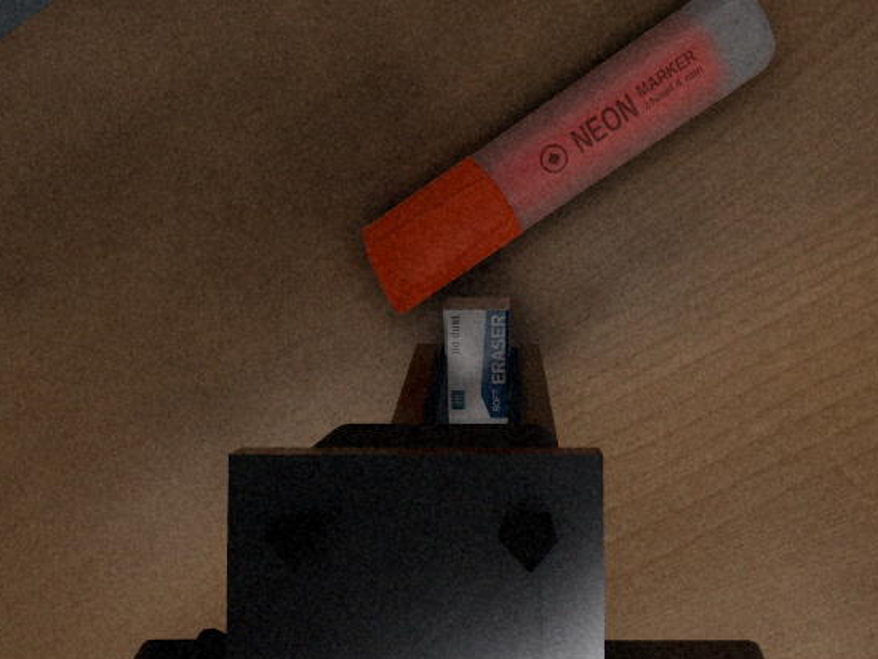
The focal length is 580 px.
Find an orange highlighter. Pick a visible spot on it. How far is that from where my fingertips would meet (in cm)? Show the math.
Where the fingertips would meet: pixel (478, 374), depth: about 16.0 cm
Orange highlighter: pixel (661, 64), depth: about 13.8 cm
Ahead = object depth - fingertip depth = 13.8 - 16.0 = -2.2 cm
Right of the fingertips: about 4.5 cm
Down from the fingertips: about -7.8 cm
Distance = sqrt(ahead^2 + right^2 + down^2) = sqrt((-2.2)^2 + 4.5^2 + (-7.8)^2) = 9.3 cm
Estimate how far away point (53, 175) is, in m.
0.158
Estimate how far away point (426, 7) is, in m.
0.148
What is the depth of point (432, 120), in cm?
15.5
